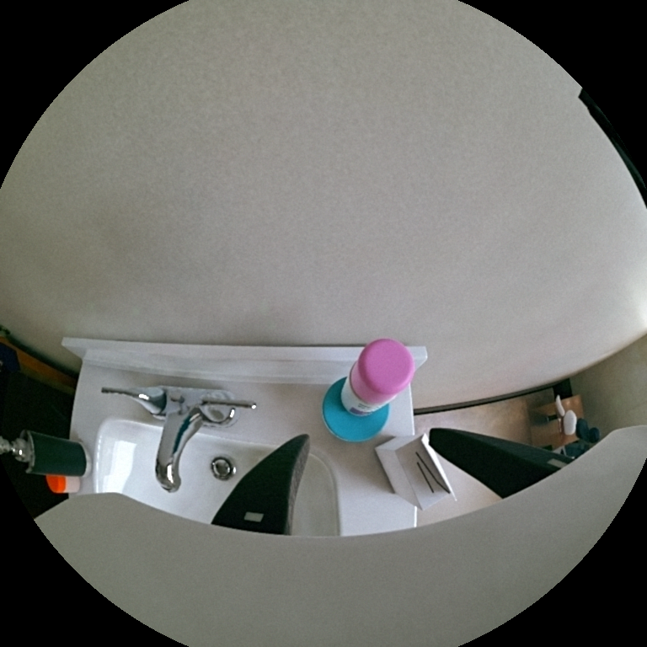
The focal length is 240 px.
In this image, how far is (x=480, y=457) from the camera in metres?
0.088

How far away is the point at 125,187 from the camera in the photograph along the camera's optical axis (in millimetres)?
85

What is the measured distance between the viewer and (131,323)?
225 millimetres

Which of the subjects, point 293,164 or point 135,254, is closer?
point 293,164

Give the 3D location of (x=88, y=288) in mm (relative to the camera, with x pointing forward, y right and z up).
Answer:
(157, -233, 35)

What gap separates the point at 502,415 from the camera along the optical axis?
1076 millimetres

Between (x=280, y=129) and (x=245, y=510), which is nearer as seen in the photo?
(x=245, y=510)

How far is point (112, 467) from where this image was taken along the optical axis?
0.838ft

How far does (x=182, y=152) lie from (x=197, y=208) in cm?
3.5

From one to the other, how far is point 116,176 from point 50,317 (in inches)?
13.31

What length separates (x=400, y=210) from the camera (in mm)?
116

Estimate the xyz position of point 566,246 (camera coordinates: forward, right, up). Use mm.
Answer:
(118, 199, 63)

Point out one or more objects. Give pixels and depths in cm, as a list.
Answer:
- white box (402, 467): 18.9 cm
- faucet handle (214, 403): 22.7 cm
- soap dispenser (83, 454): 21.5 cm

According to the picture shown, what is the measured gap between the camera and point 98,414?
0.881 feet

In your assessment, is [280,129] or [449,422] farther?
[449,422]

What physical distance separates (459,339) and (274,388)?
25.3 cm

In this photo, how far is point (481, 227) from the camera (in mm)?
120

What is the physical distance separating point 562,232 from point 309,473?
401 millimetres
